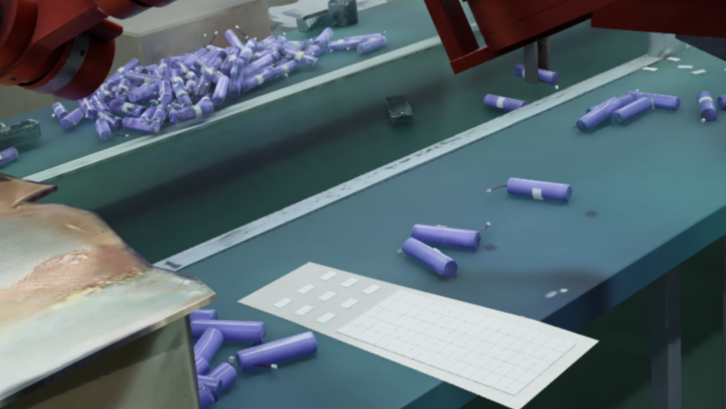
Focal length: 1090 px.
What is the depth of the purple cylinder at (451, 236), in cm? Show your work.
Physical size ≈ 6.9 cm
Opposite edges: (411, 231), (480, 240)
Size in the image = √((480 - 411)² + (240 - 231)²) = 70 px
Distance = focal length × physical size / size in the image = 1090 × 6.9 / 70 = 107.4 cm
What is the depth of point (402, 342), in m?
0.923
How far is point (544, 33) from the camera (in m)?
0.537
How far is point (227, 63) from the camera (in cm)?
183.9
